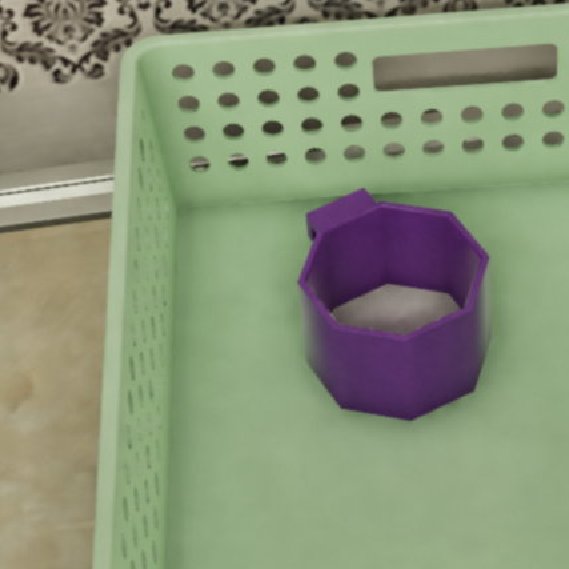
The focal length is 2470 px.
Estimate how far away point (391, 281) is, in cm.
91.3
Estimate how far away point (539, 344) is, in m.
0.889
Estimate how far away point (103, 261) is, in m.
0.953
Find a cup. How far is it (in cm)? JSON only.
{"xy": [360, 295], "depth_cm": 91.2}
